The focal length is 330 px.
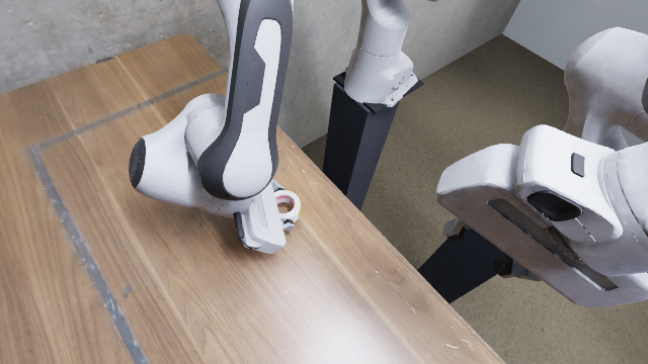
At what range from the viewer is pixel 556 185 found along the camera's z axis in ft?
0.735

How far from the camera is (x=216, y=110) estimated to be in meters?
0.436

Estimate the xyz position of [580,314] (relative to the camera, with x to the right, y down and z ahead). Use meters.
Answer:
(1.170, 0.607, 1.502)

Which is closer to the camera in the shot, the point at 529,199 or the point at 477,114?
the point at 529,199

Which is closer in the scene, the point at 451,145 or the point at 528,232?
the point at 528,232

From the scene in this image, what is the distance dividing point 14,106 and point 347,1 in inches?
45.81

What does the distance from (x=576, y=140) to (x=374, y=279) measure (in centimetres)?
44.5

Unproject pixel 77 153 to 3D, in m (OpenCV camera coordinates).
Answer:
(-0.548, -0.064, 0.733)

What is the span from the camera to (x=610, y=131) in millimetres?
524

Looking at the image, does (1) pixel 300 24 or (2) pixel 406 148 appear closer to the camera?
(1) pixel 300 24

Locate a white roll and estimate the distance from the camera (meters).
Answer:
[286, 195], 0.660 meters

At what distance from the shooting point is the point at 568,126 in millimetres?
548

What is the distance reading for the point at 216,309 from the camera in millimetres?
575

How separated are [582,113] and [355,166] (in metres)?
0.657

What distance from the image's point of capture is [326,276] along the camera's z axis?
624mm

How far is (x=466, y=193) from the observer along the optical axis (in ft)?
0.905

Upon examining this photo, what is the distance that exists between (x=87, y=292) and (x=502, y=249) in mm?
651

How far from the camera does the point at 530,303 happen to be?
4.959 ft
